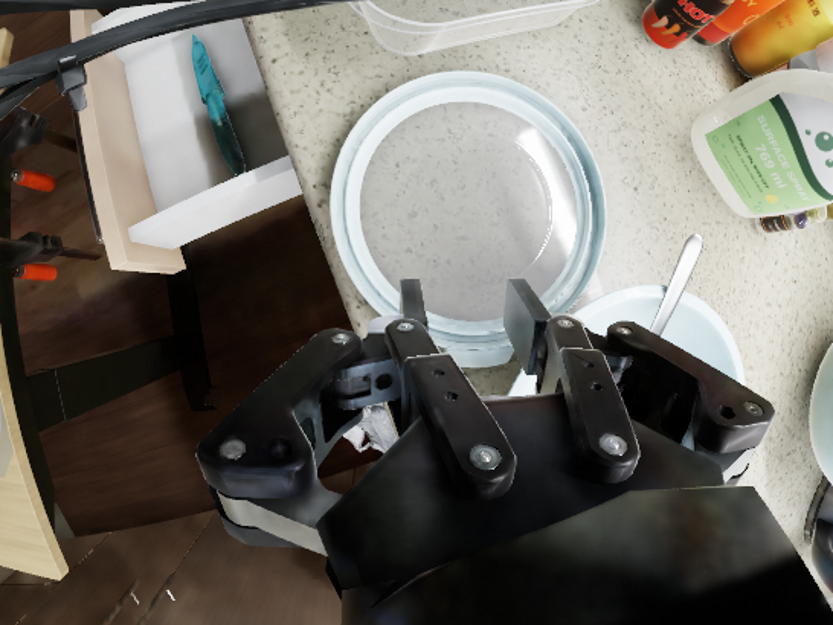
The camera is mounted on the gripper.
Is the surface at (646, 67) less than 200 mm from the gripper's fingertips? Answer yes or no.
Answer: no
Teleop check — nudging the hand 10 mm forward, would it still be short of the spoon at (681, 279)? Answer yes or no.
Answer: yes
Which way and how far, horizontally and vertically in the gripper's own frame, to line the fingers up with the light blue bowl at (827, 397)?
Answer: right 381 mm, then down 124 mm
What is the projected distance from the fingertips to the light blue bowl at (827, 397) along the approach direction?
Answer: about 30 mm
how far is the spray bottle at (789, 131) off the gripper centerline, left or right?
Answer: right 239 mm
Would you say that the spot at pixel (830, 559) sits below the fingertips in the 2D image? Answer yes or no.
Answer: yes
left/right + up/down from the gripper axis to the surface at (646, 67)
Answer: right 192 mm, then up 126 mm
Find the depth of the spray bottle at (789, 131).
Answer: about 193 mm
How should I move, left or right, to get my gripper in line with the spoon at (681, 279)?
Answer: right
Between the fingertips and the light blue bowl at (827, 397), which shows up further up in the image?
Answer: the fingertips
